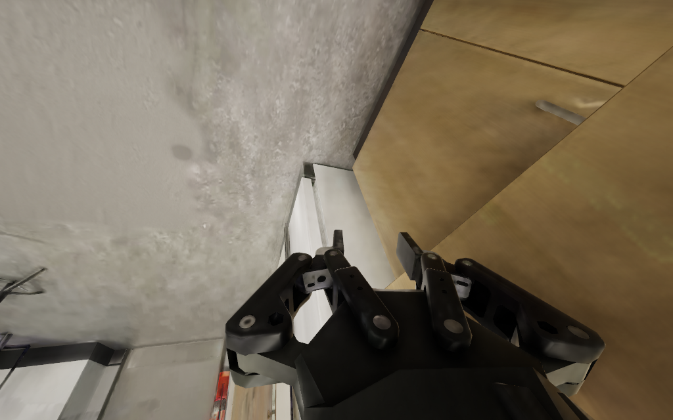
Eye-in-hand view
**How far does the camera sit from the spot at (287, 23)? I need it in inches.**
22.0 inches

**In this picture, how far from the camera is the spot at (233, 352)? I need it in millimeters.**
79 millimeters

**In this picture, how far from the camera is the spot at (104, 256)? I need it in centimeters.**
111.1 centimeters

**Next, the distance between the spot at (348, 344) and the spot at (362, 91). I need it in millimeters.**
809 millimeters

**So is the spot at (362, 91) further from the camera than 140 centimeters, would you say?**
no

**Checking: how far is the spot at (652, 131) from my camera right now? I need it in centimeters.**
9.3 centimeters

